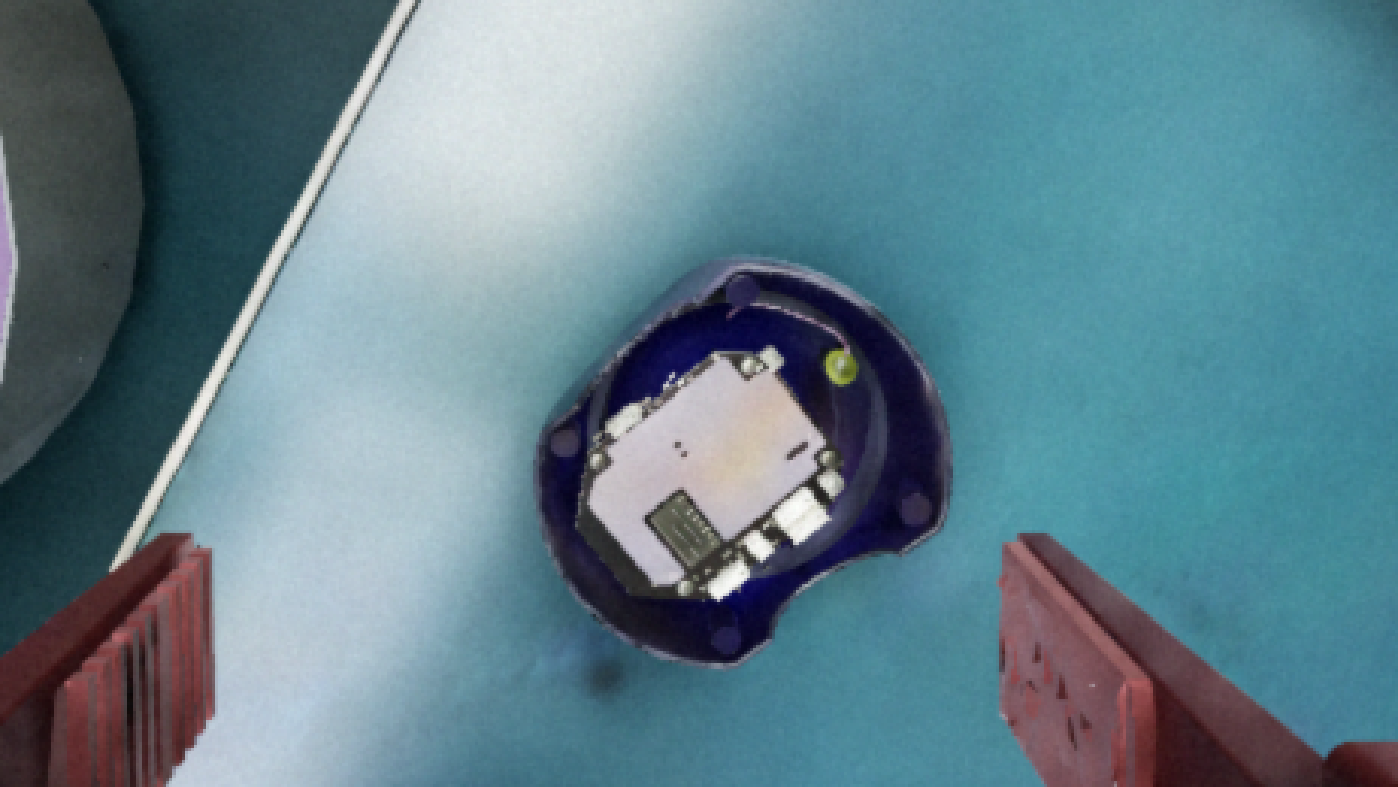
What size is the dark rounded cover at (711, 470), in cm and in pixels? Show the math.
Actual span ~ 10.7 cm
Edges: (557, 574), (907, 339)
Span in the image = sqrt((907 - 557)**2 + (574 - 339)**2) = 422 px
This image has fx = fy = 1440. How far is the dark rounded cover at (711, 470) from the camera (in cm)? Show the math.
Distance = focal length * actual span / span in the image = 1440 * 10.7 / 422 = 36.5 cm
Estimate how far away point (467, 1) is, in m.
0.38
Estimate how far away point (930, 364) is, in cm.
40.0
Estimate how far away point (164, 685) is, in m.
0.15
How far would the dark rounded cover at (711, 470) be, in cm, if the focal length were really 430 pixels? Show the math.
Distance = focal length * actual span / span in the image = 430 * 10.7 / 422 = 10.9 cm
